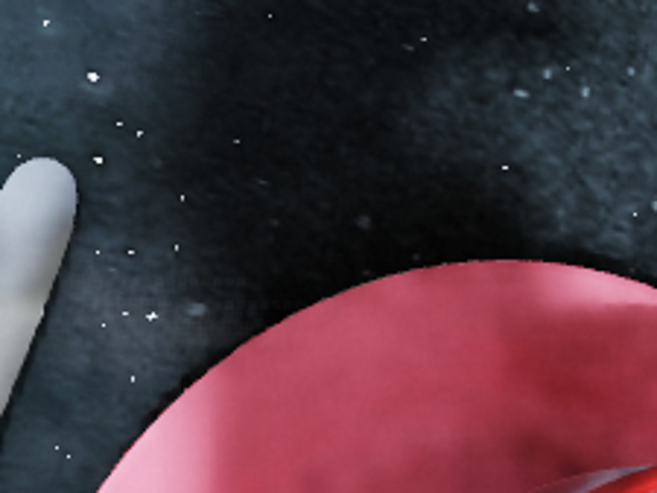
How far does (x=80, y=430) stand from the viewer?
0.729ft

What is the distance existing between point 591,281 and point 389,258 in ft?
0.162

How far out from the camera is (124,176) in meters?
0.232

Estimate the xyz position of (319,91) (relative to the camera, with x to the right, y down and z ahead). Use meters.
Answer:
(-0.002, -0.039, 0.245)

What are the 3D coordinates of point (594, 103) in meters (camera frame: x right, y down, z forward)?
(0.072, -0.039, 0.261)

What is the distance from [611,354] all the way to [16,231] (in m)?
0.141

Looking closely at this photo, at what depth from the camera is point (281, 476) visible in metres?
0.220

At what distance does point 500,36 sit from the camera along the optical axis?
25.8cm

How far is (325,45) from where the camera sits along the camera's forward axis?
0.247 meters

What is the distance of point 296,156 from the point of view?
0.793ft

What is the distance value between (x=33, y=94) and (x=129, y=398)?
0.243ft

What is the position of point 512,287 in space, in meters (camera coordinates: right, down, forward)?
(0.042, 0.009, 0.223)

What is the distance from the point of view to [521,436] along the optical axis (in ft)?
0.782

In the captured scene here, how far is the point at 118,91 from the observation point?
0.234 metres

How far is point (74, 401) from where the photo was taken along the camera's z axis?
223 millimetres
